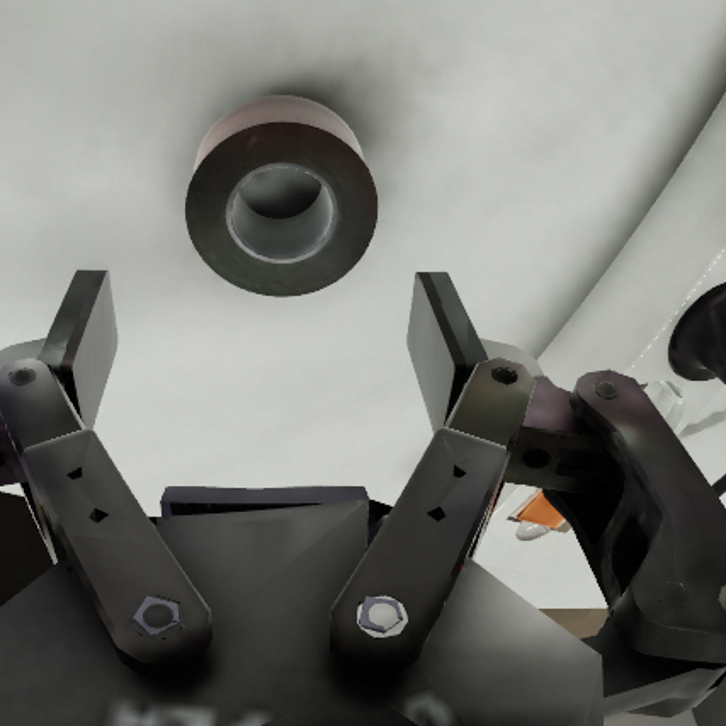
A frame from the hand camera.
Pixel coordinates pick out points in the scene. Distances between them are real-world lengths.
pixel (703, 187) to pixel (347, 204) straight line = 5 inches
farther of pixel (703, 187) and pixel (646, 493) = pixel (703, 187)
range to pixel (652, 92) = 8 inches
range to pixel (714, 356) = 8 inches
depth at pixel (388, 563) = 3 inches
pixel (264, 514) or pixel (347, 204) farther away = pixel (347, 204)
